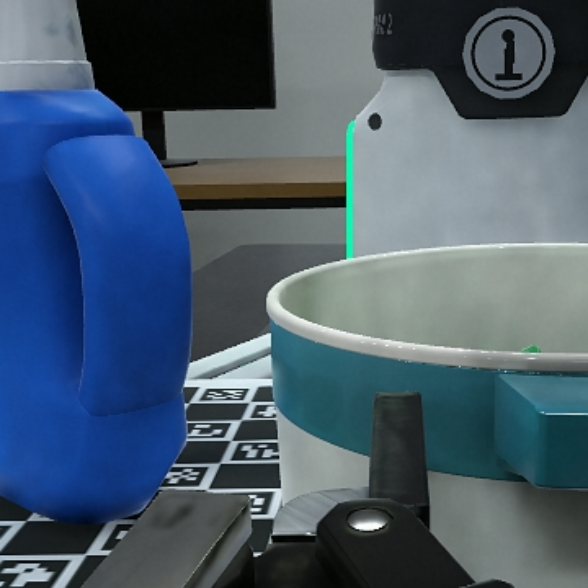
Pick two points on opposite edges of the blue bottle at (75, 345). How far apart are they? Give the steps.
Physical size ≈ 10.1 cm
Edges: (68, 90), (80, 524)
Apparent size = √((80 − 68)² + (524 − 90)²) = 434 px
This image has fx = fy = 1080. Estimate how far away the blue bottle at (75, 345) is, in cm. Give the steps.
Depth = focal length × physical size / apparent size = 1080 × 10.1 / 434 = 25.1 cm
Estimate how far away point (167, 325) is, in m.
0.248
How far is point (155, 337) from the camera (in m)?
0.247
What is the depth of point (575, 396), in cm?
15.9
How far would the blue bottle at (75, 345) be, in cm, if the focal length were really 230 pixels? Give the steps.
Depth = focal length × physical size / apparent size = 230 × 10.1 / 434 = 5.4 cm
